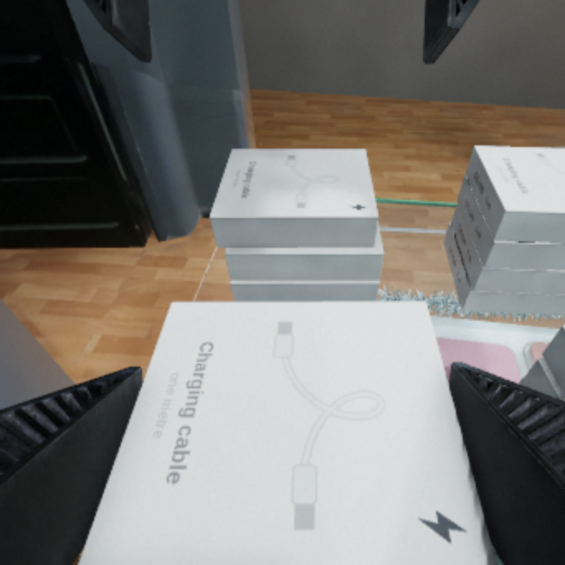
hand lateral shift for the white cable box seen at (288, 260): Left 0.9 cm
approach-axis distance from the gripper tips to the white cable box seen at (288, 260): 8.5 cm
the cable box seen at (527, 276) left-right relation to gripper: Right
camera-to-cable box seen at (527, 276) distance: 21.6 cm
Image vertical correction to aim the fingers at the cable box seen at (527, 276): Up
